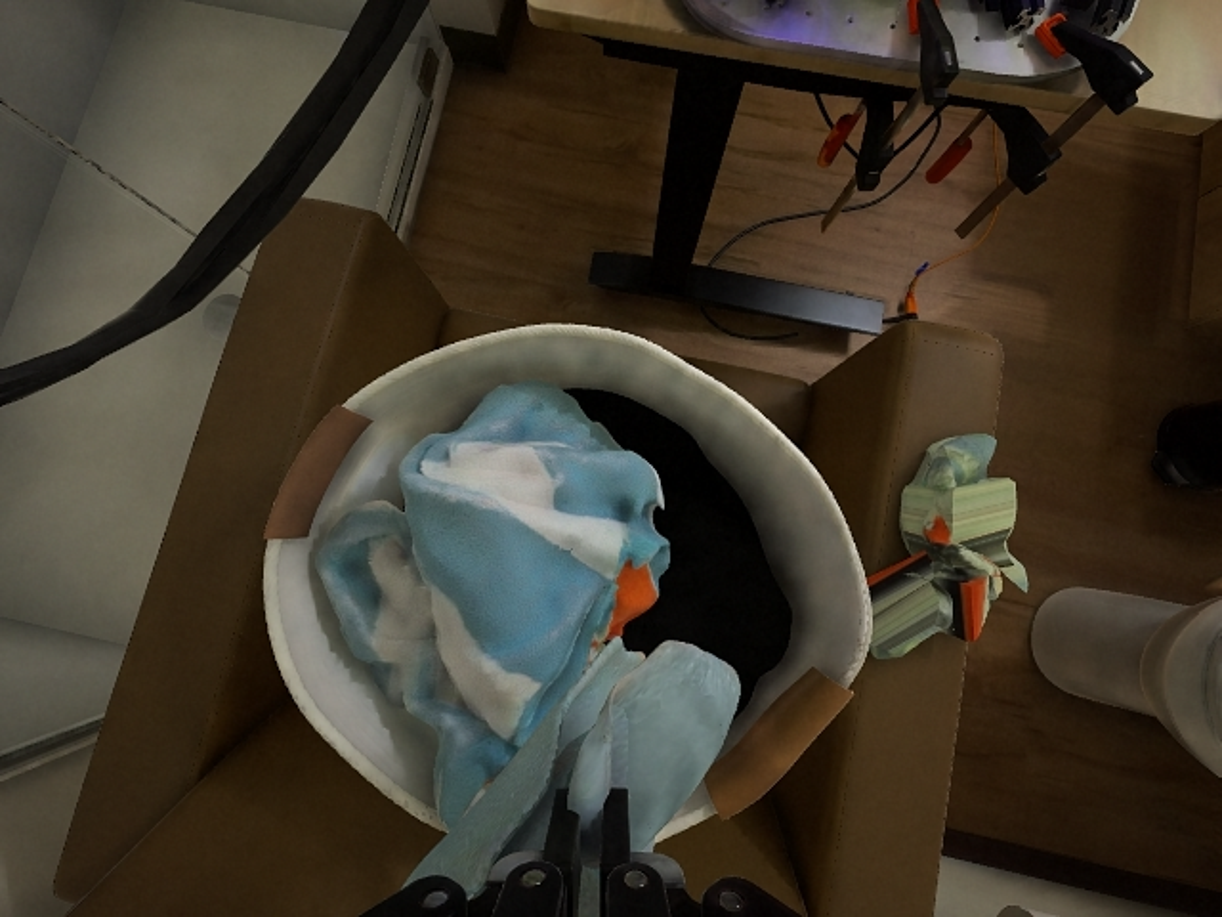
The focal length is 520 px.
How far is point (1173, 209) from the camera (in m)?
1.273
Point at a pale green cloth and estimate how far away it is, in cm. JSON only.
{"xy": [905, 595], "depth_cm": 43.4}
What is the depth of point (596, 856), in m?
0.138
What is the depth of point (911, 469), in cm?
48.7
